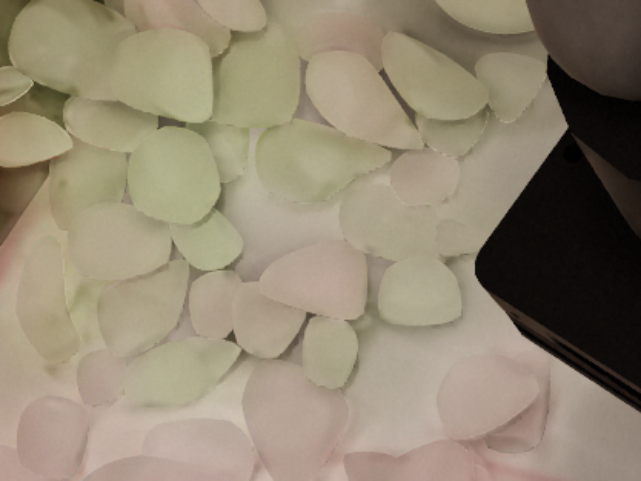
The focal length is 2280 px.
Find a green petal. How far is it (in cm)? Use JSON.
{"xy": [220, 245], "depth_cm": 62.8}
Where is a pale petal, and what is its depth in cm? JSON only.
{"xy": [363, 99], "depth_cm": 62.9}
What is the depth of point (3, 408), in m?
0.629
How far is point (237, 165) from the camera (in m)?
0.635
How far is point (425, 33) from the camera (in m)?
0.638
